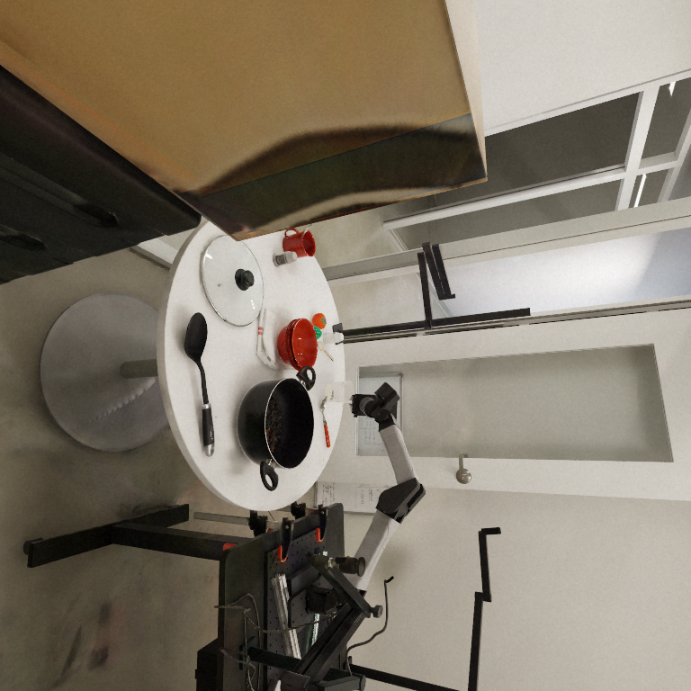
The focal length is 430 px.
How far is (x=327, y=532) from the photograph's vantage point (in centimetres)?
137.4

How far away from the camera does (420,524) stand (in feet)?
8.462

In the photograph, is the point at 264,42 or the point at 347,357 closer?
the point at 264,42

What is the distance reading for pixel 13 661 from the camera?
4.077 feet

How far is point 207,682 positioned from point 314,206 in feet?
3.670

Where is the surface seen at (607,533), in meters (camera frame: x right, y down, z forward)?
(1.336, 0.960, 2.172)

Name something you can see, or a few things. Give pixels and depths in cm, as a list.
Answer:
- black pot (291,391): 126.7 cm
- black ladle (192,346): 99.8 cm
- glass pot lid (223,283): 108.4 cm
- red bowl (304,344): 138.9 cm

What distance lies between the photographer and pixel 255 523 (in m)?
1.151

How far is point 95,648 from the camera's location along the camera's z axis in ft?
4.790

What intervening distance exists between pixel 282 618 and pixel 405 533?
5.498 feet

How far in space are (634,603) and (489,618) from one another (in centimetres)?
70.6

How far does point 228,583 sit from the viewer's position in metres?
0.951

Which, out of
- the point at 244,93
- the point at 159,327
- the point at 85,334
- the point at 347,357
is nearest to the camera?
the point at 244,93

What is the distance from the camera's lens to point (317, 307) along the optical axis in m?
1.577

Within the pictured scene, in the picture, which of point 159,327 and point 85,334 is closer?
point 159,327

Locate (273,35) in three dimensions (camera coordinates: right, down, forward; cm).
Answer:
(-7.7, -32.8, 45.1)

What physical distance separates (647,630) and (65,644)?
2444 millimetres

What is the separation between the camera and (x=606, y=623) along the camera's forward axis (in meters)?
2.083
